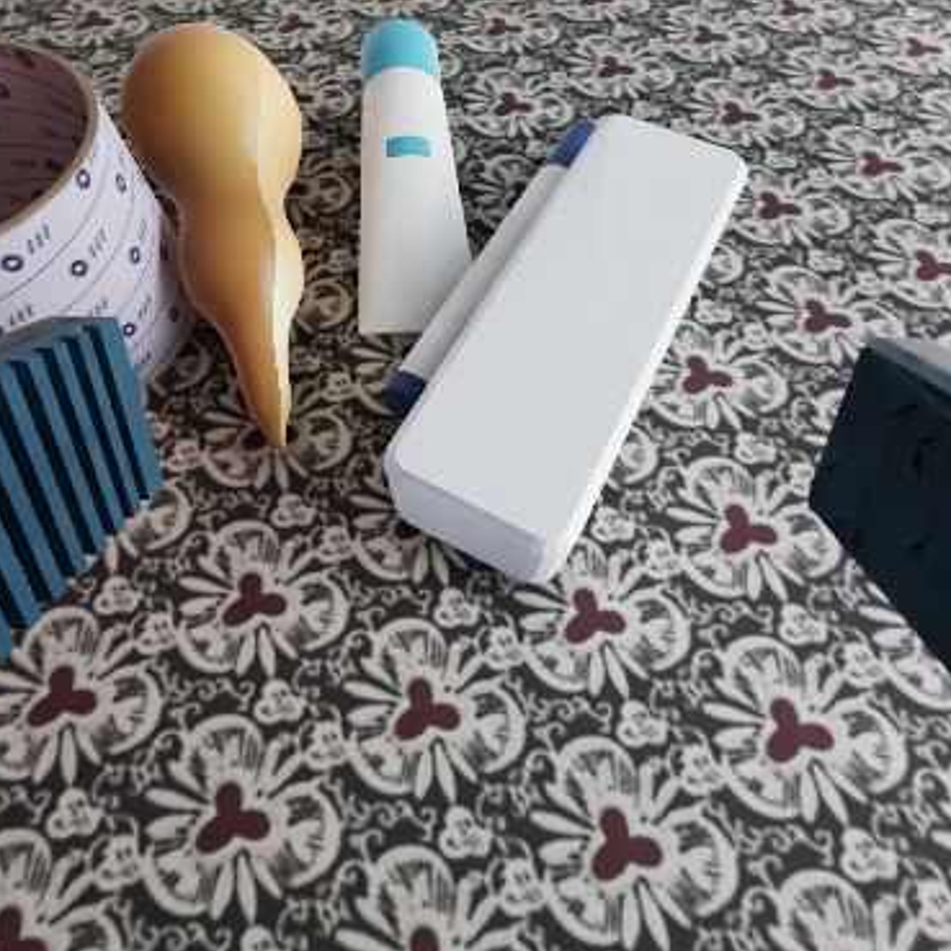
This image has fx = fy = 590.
A gripper closing on the white rectangular case located at <648, 210> needs an opening of about 46 millimeters.
